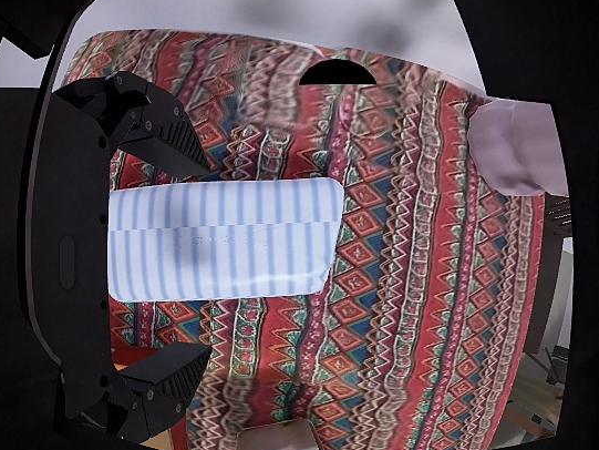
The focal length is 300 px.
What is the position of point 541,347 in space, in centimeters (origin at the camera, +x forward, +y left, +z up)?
(118.6, -136.8, -67.7)

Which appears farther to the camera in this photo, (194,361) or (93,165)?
(194,361)

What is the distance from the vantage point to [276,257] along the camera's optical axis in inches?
9.93

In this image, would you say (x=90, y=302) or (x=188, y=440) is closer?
(x=90, y=302)

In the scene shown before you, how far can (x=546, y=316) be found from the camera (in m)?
0.683

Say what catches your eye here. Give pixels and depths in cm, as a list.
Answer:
- blue white tissue pack (218, 255): 24.8 cm

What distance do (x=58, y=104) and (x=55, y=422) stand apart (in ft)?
0.236

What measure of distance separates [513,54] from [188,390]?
176mm

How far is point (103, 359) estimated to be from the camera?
0.066 m

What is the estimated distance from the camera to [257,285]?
0.827 ft

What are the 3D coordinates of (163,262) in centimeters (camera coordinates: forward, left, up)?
(24.3, 12.0, -3.2)

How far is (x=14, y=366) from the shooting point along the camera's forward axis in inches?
0.56

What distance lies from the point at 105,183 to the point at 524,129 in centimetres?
37.3

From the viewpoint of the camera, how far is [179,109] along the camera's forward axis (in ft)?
0.468

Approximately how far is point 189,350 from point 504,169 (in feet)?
1.267

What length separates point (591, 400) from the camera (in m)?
0.008

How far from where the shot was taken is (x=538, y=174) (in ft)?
0.859
